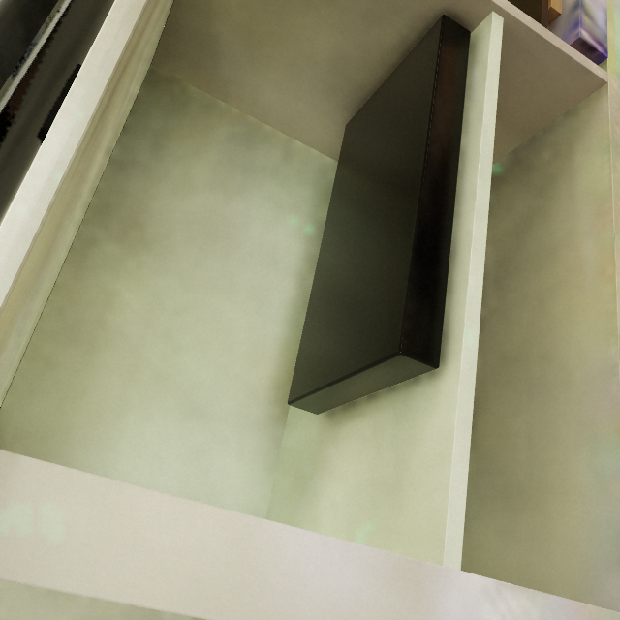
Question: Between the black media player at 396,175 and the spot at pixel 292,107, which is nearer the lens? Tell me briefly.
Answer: The black media player at 396,175.

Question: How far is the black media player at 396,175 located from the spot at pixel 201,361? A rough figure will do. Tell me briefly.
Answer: Best guess: 12 inches.

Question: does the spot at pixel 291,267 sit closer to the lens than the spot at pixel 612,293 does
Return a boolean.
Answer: false

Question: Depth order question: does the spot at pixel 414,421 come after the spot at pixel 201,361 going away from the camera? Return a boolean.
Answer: false

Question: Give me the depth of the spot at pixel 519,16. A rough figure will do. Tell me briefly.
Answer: Depth: 24 inches.

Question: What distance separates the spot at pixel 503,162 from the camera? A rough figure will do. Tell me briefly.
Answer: Looks like 31 inches.

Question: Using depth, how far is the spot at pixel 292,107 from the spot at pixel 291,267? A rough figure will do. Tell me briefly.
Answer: Looks like 8 inches.

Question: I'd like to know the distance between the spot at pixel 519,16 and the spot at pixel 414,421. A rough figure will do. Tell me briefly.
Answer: Best guess: 17 inches.

